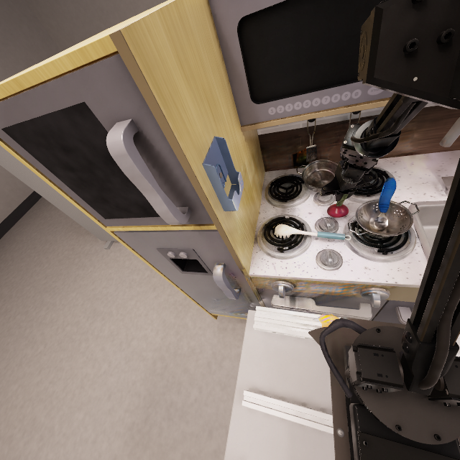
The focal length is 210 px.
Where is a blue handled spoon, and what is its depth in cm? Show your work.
Location: (384, 200)
Endpoints: (379, 229), (391, 177)
Apparent size = √((391 − 379)² + (229 − 177)²) = 53 px
True size ≈ 11.2 cm
Depth = focal length × true size ÷ apparent size = 210 × 11.2 ÷ 53 = 44.4 cm
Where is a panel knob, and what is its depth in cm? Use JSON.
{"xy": [370, 296], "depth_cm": 45.4}
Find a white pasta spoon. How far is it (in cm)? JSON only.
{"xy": [286, 230], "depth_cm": 50.4}
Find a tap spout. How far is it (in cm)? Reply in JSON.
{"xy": [451, 136], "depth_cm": 40.1}
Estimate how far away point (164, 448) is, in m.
0.83
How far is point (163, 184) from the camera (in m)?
0.33
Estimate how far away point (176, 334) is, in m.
1.09
